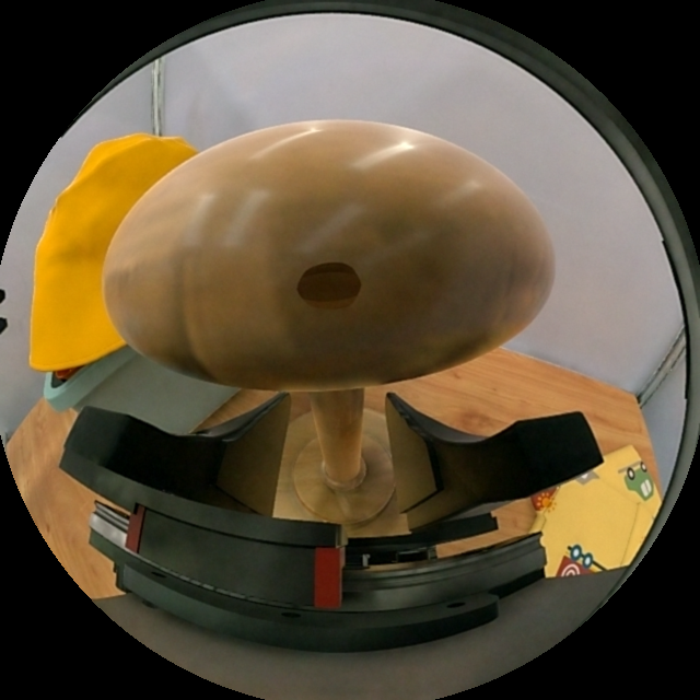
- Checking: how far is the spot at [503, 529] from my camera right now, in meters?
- 0.150 metres
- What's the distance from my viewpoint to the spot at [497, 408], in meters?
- 0.254 metres
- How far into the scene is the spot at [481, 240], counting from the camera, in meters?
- 0.019 metres
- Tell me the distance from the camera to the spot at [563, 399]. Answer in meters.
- 0.253 metres
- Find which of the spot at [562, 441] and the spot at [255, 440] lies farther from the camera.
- the spot at [255, 440]
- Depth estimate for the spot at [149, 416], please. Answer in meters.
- 0.169 metres
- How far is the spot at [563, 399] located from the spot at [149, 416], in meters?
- 0.492 metres
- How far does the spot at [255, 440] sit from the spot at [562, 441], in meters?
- 0.096 metres
